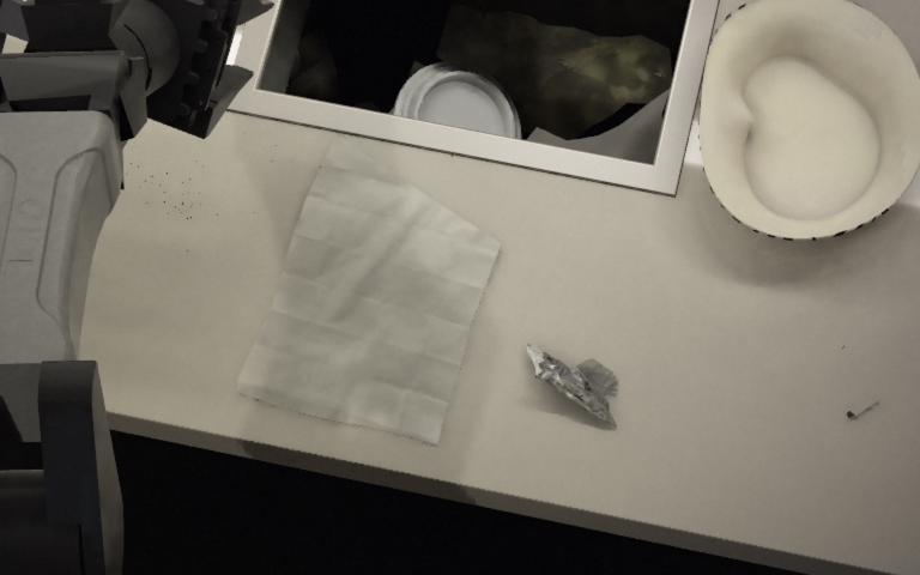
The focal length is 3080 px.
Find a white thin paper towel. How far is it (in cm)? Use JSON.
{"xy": [346, 280], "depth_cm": 187.4}
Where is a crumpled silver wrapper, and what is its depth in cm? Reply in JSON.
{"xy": [604, 382], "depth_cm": 184.3}
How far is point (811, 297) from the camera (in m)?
1.86
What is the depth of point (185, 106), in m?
1.78
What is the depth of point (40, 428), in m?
1.45
